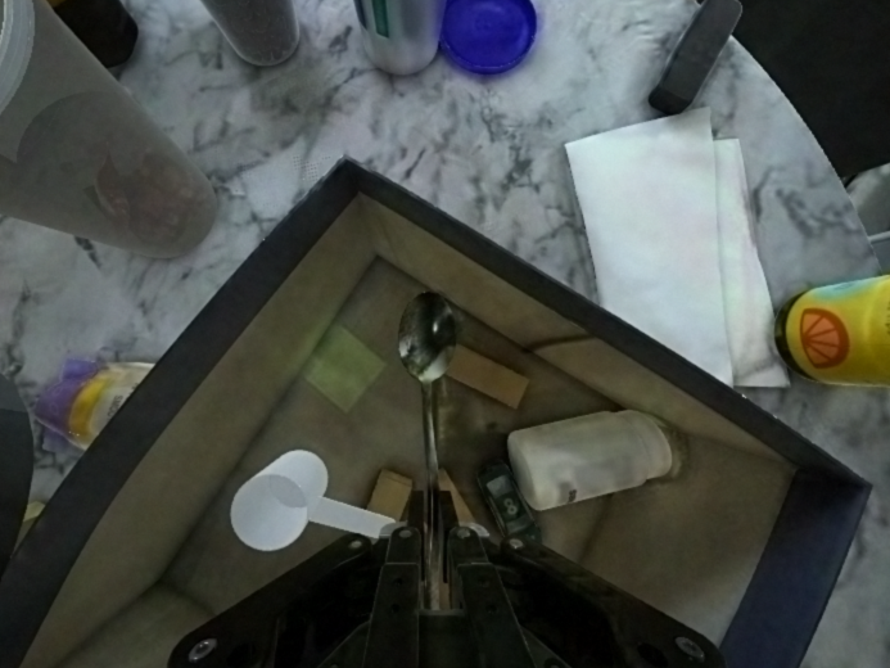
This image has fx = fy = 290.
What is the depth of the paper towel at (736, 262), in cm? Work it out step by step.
True span ≈ 20.5 cm
Opposite edges: (714, 155), (762, 386)
Apparent span = √((762 − 714)² + (386 − 155)²) = 236 px
Distance from the camera = focal length × true span ÷ apparent span = 290 × 20.5 ÷ 236 = 25.2 cm
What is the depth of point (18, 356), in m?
0.232
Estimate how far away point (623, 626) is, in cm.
7.4
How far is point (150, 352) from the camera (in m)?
0.235
